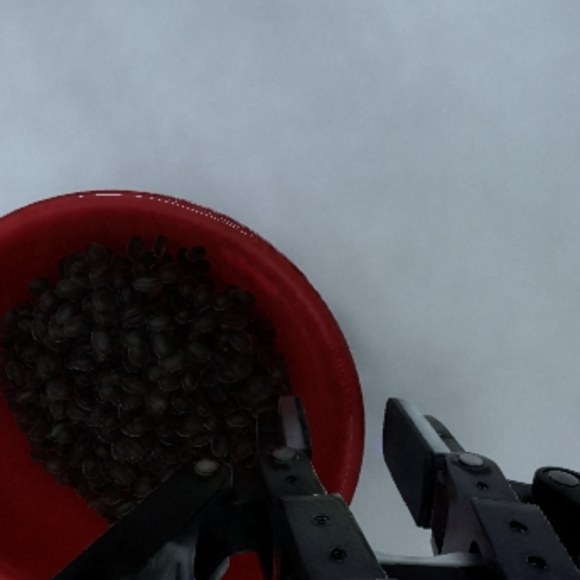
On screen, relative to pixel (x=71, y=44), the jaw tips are lower.
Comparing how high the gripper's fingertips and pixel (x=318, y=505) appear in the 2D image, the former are higher.
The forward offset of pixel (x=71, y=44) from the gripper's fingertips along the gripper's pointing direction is 0.07 m.
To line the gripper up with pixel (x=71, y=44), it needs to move 0.10 m left.
